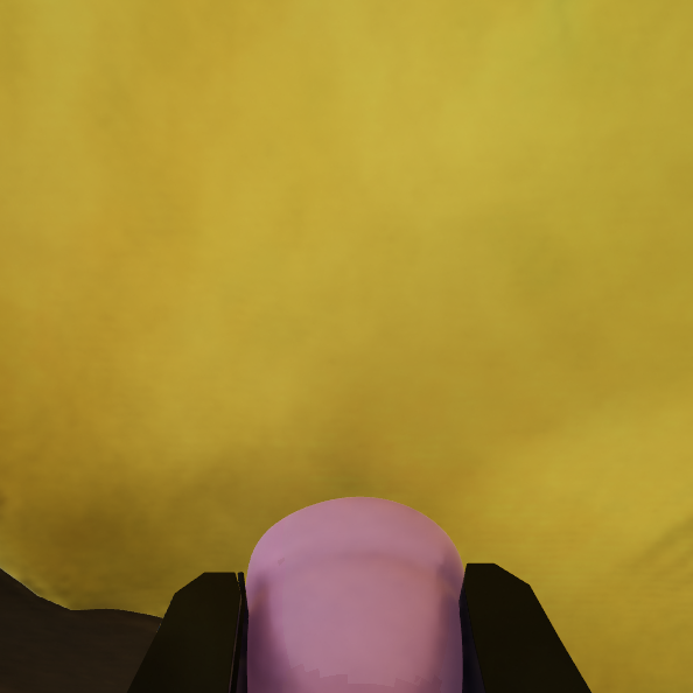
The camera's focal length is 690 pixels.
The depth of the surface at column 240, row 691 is 10.8 centimetres.
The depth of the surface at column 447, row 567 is 12.6 centimetres.
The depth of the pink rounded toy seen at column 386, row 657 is 10.8 centimetres.
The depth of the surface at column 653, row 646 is 19.2 centimetres.
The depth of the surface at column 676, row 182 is 12.4 centimetres.
